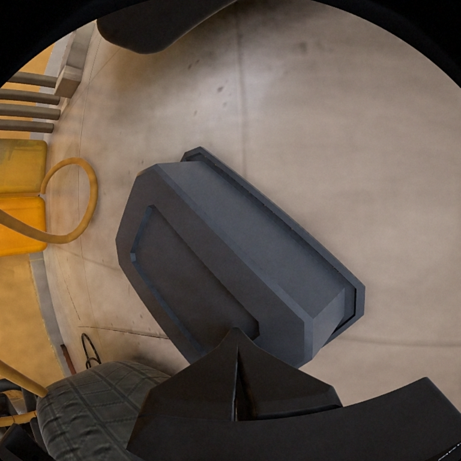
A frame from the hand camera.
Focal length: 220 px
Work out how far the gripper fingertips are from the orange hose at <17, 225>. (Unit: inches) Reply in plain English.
From the fingertips, the distance to the orange hose at <17, 225> comes to 10.7 inches.

